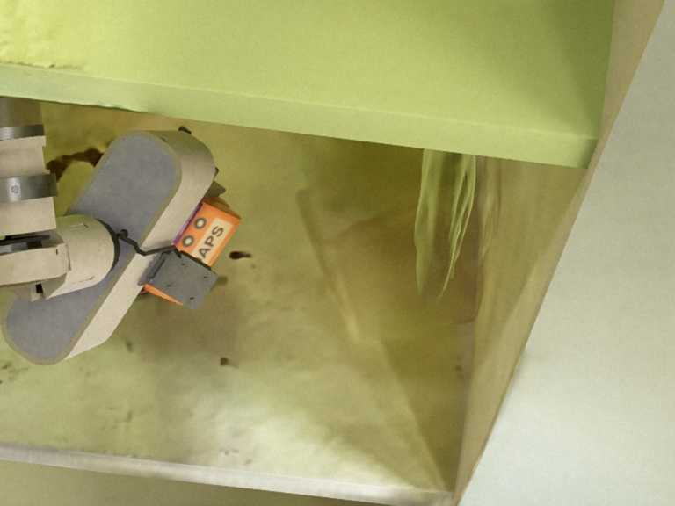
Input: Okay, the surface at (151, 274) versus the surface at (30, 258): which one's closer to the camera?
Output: surface at (30, 258)
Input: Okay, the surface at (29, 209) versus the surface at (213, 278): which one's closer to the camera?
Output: surface at (29, 209)
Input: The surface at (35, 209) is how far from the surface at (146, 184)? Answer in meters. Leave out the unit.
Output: 0.15
